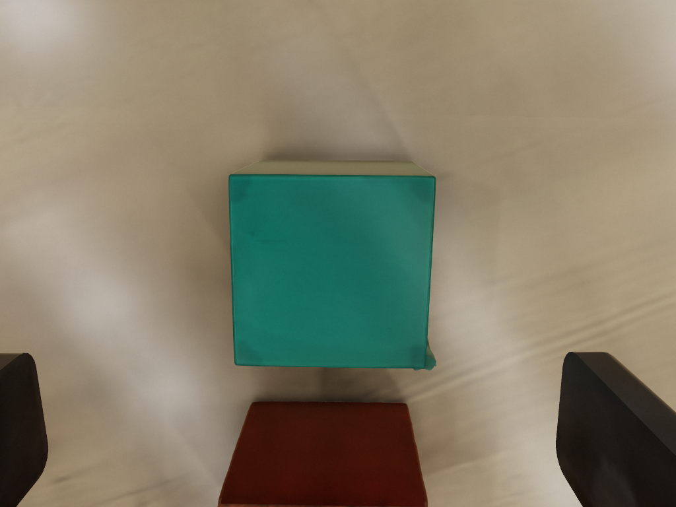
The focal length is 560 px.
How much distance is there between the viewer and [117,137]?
0.162 m

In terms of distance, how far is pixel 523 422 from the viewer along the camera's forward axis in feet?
0.592

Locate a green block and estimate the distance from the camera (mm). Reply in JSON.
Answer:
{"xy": [347, 285], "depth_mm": 124}

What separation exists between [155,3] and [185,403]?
119 millimetres

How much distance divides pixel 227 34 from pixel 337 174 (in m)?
0.063

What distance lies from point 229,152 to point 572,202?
0.328 feet

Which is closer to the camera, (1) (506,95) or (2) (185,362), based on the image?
(1) (506,95)

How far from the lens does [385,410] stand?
174mm

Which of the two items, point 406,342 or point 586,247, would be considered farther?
point 586,247

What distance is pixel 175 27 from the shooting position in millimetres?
154

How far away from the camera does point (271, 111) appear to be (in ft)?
0.523

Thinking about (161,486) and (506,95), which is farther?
(161,486)

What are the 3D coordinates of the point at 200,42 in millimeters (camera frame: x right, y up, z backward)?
(-38, 58, -155)

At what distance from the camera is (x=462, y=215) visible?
0.165m

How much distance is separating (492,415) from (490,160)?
8.1 cm

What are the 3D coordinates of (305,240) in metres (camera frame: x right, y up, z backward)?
(-0.007, 0.003, -0.122)

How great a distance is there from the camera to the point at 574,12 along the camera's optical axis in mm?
151

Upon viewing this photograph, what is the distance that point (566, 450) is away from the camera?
90mm
